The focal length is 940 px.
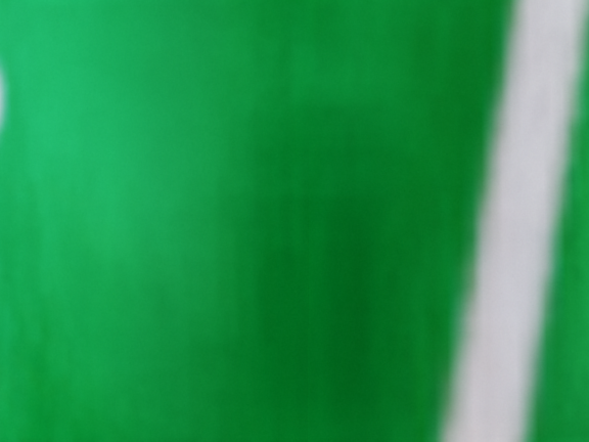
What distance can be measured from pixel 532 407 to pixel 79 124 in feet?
0.06

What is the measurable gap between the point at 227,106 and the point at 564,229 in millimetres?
12

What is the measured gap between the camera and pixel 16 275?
34 millimetres

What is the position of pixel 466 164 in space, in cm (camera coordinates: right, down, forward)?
(0.6, -0.2, 3.2)

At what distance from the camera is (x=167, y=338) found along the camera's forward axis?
32 millimetres

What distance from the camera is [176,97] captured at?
0.03 m

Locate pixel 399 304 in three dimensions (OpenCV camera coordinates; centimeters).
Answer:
(0.3, 0.3, 3.1)

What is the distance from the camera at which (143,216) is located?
0.106 feet

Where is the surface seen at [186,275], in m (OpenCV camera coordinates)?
(-0.004, 0.002, 0.032)

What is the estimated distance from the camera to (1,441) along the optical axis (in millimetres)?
33

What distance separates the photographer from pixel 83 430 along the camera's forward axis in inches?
1.27

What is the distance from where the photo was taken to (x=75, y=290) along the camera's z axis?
33mm

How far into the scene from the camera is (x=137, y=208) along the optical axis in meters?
0.03

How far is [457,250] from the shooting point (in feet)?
0.10
